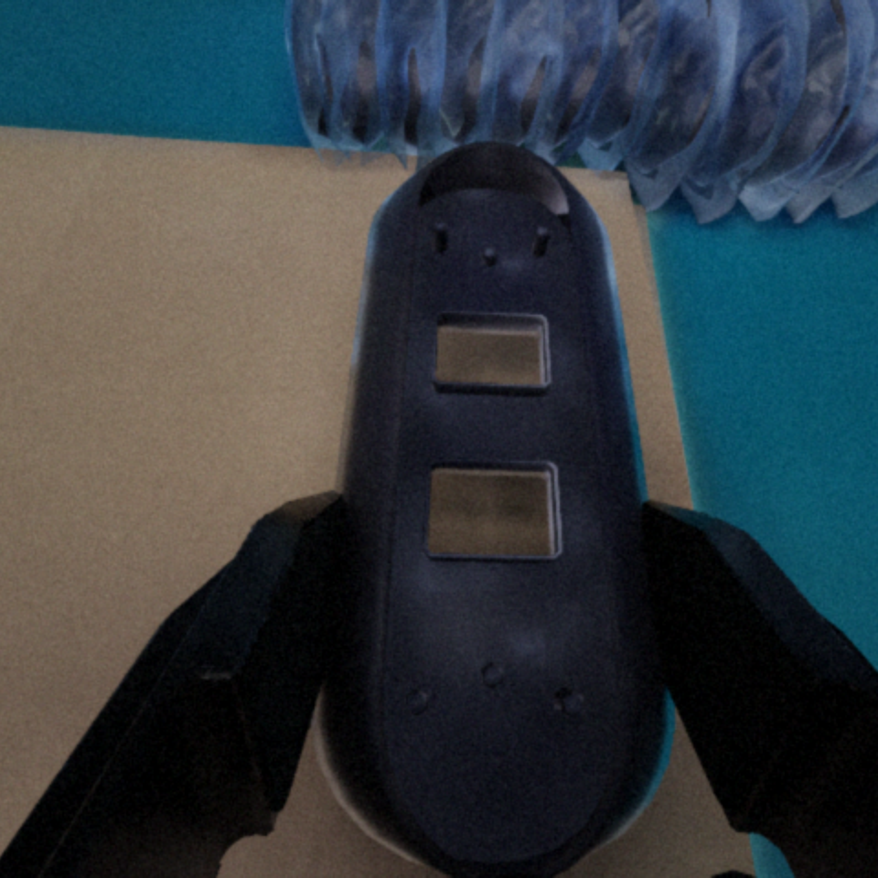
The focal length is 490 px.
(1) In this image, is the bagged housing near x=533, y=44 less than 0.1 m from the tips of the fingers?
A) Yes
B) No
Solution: B) No
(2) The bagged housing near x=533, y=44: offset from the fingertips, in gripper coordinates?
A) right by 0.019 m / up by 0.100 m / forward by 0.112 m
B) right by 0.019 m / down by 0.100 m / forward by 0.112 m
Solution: A) right by 0.019 m / up by 0.100 m / forward by 0.112 m
